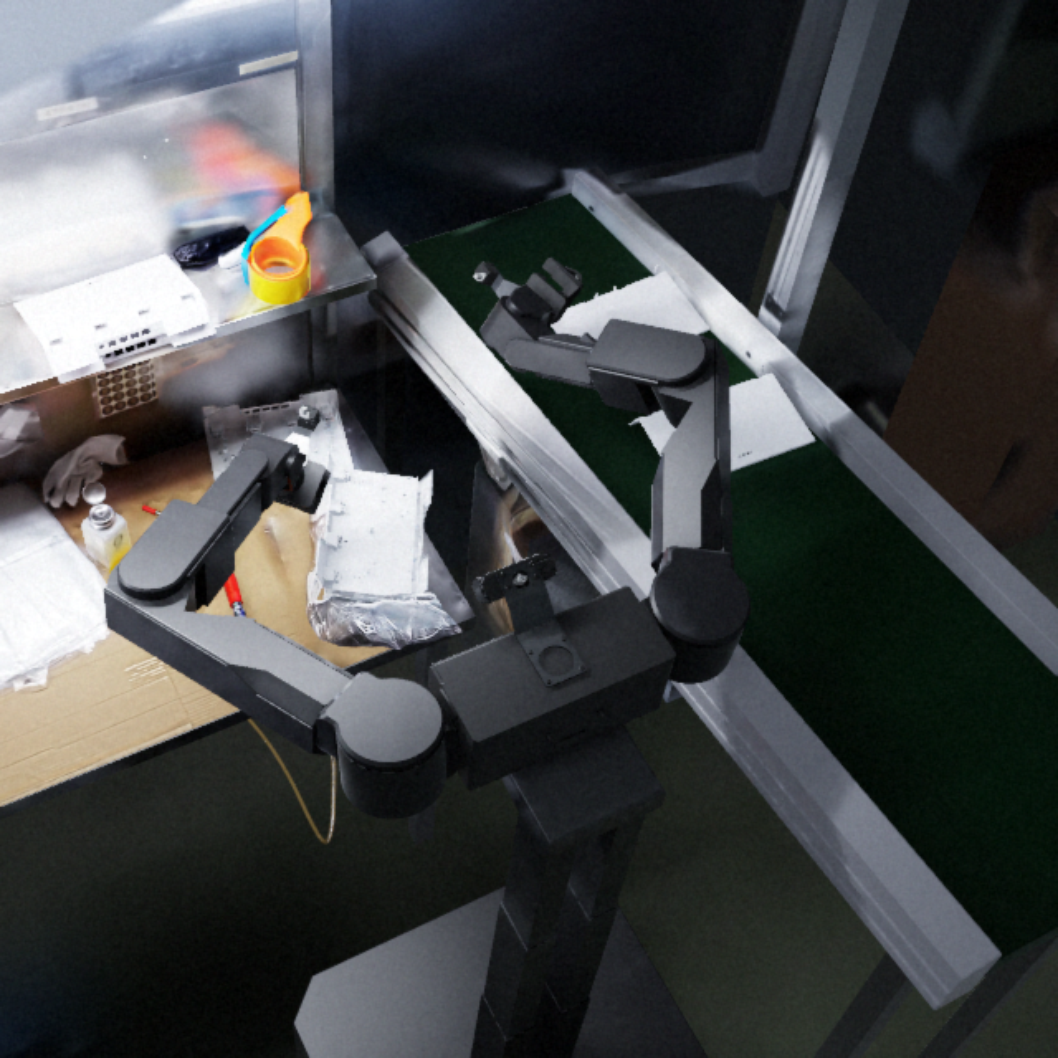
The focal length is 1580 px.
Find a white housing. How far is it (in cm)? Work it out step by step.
Position in the image: (70, 328)
Opposite edges: (38, 338), (195, 286)
Apparent span = √((195 − 38)² + (338 − 286)²) = 165 px
Physical span ≈ 22.6 cm
Distance from the camera = focal length × physical span ÷ apparent span = 1580 × 22.6 ÷ 165 = 216.4 cm
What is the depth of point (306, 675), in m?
1.788
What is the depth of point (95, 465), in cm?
256.0
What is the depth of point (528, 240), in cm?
267.5
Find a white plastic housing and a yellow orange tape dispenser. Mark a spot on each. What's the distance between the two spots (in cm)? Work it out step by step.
White plastic housing: pixel (364, 524), depth ≈ 246.5 cm
Yellow orange tape dispenser: pixel (290, 225), depth ≈ 230.5 cm
Offset in the image plane ≈ 44.4 cm
Depth offset = 246.5 − 230.5 = 16.0 cm
Distance = √(offset in the image plane² + depth offset²) = √(44.4² + 16.0²) = 47.2 cm
